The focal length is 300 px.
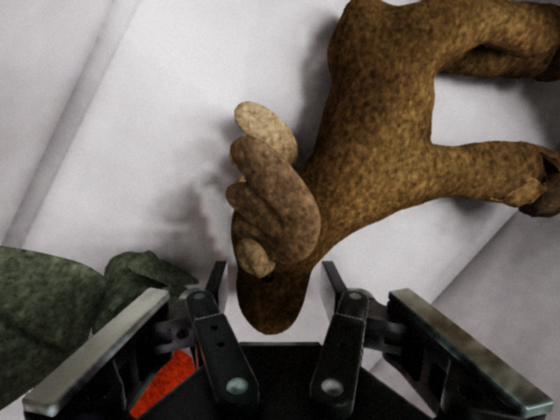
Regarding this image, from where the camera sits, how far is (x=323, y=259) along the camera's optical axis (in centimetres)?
20.8

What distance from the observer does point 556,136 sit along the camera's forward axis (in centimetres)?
19.4

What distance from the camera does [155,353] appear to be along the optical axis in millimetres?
124

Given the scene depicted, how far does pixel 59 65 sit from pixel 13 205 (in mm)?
96

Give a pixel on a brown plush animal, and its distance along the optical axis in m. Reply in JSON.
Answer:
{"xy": [352, 161], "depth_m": 0.138}

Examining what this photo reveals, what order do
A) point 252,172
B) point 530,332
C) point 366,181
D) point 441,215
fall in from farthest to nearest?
point 441,215
point 530,332
point 366,181
point 252,172

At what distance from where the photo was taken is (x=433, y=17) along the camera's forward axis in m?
0.13

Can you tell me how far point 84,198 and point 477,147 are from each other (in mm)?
228

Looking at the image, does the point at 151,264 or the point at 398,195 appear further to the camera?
the point at 151,264

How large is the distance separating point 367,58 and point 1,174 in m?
0.20

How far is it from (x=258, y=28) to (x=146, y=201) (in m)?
0.12

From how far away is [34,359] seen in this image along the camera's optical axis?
13.7 cm

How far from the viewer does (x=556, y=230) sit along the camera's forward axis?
18.0 cm

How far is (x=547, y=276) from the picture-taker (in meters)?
0.17

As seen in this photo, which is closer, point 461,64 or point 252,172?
point 252,172

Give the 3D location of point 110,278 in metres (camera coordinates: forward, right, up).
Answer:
(0.186, -0.108, -0.044)

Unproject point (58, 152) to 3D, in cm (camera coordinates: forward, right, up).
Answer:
(18.2, -14.0, 3.6)

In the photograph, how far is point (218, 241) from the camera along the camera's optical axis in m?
0.20
